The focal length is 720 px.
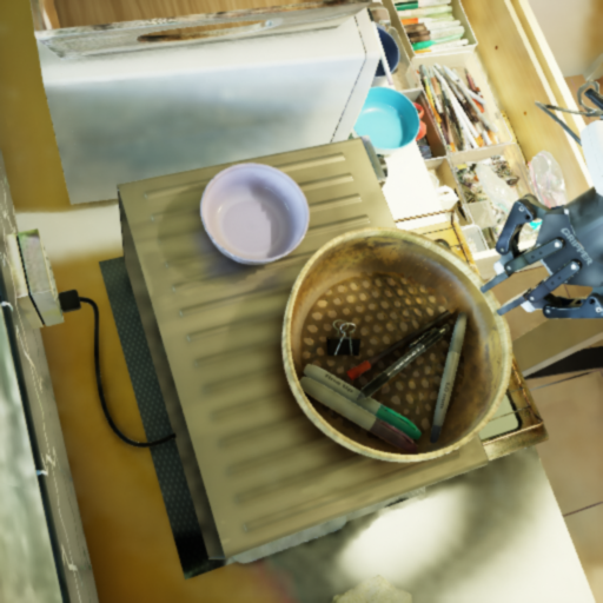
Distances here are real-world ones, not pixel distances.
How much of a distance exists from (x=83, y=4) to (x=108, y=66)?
8.0cm

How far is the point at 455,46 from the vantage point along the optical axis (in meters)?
1.511

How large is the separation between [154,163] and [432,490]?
59.4 cm

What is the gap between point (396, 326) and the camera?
2.616 ft

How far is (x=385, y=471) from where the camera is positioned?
749 mm

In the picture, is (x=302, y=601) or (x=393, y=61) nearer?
(x=302, y=601)

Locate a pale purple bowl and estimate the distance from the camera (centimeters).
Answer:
[273, 206], 82.1 centimeters

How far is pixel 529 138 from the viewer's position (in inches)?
57.65

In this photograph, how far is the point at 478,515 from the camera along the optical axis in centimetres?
101.6

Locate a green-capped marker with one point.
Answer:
(342, 391)

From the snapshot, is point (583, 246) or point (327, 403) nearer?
point (583, 246)

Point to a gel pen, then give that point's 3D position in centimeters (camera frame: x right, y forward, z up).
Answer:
[370, 389], at (7.1, 74.0, -9.0)

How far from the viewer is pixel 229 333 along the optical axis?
765 millimetres

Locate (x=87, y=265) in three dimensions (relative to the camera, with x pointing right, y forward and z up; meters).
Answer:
(-0.304, 1.023, 0.051)

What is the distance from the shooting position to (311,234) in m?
0.823

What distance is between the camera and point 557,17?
2.160 m

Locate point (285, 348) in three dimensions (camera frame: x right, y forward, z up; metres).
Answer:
(-0.016, 0.709, -0.046)

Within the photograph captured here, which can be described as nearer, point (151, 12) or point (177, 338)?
point (177, 338)

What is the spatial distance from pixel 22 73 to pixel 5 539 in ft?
2.527

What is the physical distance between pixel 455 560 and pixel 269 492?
0.398 m
